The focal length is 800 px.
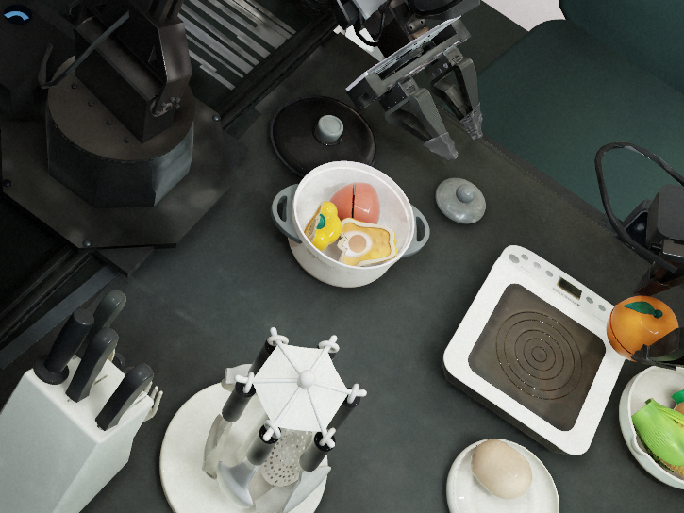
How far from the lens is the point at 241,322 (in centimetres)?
72.7

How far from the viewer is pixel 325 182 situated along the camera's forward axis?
2.595ft

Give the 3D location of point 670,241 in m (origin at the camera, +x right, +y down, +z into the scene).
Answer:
(0.231, -0.010, 0.571)

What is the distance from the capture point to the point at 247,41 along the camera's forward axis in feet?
2.926

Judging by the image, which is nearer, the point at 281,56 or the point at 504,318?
the point at 504,318

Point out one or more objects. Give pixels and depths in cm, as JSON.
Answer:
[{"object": "stove", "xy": [503, 359], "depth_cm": 74.5}, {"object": "black handled sharpening steel", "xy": [60, 355], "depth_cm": 51.3}, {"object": "utensil", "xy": [240, 478], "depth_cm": 57.9}, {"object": "toy pepper", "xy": [325, 223], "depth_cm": 73.6}]

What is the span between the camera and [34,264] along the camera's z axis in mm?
700

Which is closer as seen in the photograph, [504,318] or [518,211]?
[504,318]

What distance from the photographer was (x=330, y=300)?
76.4 cm

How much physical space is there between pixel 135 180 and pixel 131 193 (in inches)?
0.84

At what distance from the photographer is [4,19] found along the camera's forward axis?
72.1 centimetres

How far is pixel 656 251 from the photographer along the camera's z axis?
1.876 ft

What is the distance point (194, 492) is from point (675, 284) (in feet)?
1.477

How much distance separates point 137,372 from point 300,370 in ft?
0.336

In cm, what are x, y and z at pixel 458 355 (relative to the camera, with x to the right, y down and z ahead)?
(10.6, 9.0, 73.5)

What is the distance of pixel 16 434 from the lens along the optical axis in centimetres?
53.4

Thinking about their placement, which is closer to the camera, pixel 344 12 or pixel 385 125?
pixel 344 12

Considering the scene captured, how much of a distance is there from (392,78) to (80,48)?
0.286 metres
